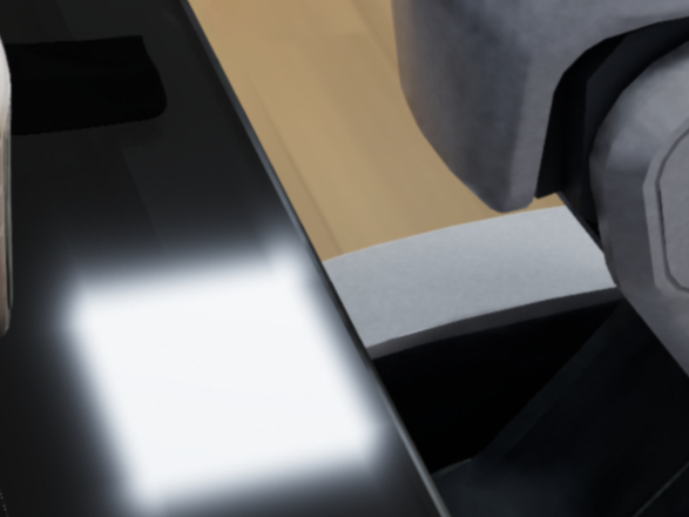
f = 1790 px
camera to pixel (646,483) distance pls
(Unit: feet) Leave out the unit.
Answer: 4.5
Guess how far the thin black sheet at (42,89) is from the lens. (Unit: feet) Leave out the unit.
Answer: 3.3
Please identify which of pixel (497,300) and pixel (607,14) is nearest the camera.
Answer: pixel (607,14)
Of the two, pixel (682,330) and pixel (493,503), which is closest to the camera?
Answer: pixel (682,330)
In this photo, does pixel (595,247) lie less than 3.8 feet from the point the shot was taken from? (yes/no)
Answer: No.
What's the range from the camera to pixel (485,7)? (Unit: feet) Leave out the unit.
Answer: 3.0
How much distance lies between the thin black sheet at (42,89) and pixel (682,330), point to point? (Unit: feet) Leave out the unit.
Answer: 1.3
